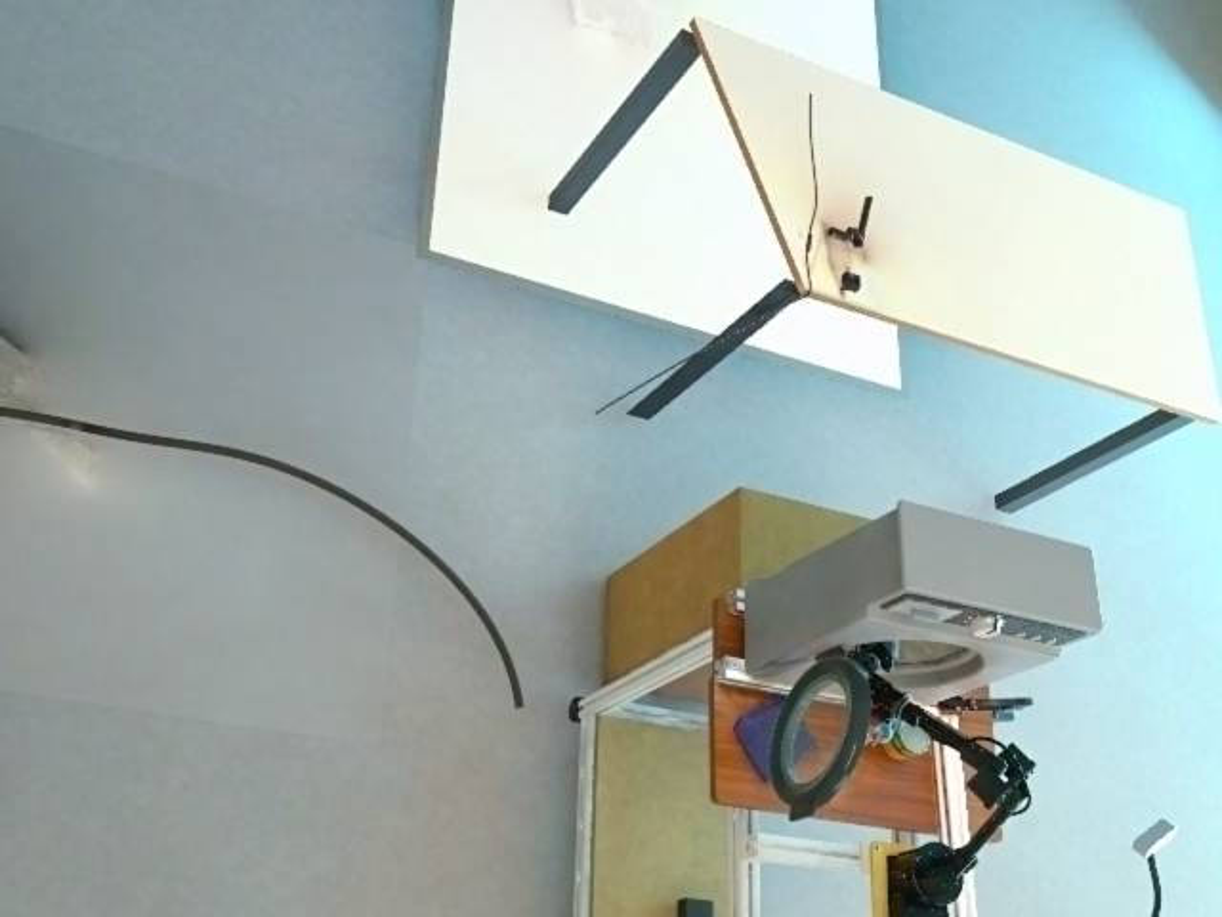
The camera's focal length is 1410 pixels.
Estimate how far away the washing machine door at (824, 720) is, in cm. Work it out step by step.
Physical size ≈ 24.4 cm
Edges: (790, 807), (849, 659)
Size in pixels = √((849 − 790)² + (807 − 659)²) = 159 px
Distance from the camera = focal length × physical size / size in pixels = 1410 × 24.4 / 159 = 216.4 cm
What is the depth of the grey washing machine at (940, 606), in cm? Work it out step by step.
Physical size ≈ 54.3 cm
Edges: (762, 577), (1099, 633)
Size in pixels = √((1099 − 762)² + (633 − 577)²) = 342 px
Distance from the camera = focal length × physical size / size in pixels = 1410 × 54.3 / 342 = 223.9 cm
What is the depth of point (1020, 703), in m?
2.604
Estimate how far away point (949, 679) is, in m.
2.398
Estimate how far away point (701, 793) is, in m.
3.004
